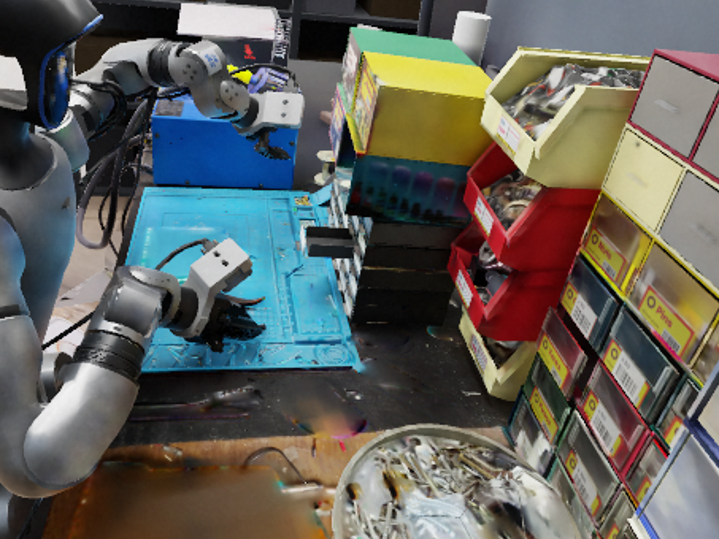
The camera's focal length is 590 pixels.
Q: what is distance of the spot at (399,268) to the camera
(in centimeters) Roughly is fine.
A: 75 cm
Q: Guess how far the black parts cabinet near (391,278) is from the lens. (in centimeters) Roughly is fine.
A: 76 cm
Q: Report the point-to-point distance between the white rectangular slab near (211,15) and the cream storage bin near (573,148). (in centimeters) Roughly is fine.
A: 100 cm
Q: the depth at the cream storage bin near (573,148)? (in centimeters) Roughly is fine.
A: 53 cm
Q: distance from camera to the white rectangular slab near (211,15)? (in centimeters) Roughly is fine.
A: 125 cm
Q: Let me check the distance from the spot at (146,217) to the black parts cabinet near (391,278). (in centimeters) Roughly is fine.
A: 44 cm
